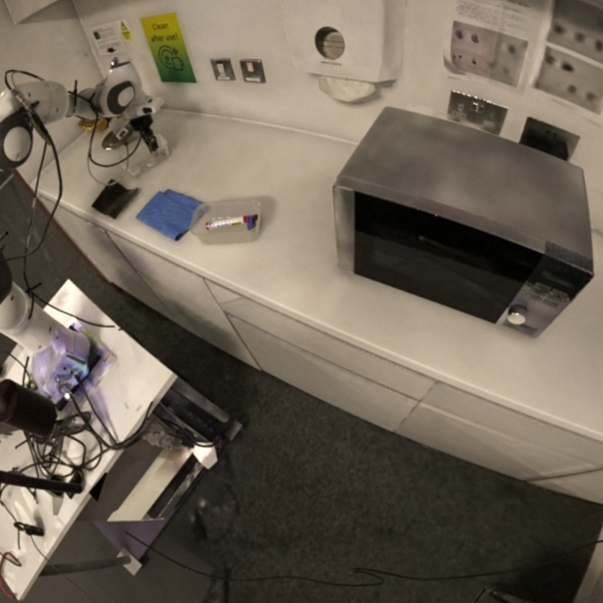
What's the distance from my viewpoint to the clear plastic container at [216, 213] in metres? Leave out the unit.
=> 0.873
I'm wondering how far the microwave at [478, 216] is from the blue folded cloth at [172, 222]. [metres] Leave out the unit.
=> 0.749
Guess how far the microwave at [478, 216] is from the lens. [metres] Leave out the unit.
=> 0.480
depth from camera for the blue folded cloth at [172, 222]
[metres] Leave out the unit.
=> 0.894
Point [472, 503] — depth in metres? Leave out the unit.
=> 1.202
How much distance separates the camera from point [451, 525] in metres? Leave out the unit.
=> 1.171
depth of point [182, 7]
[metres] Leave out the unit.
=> 0.790
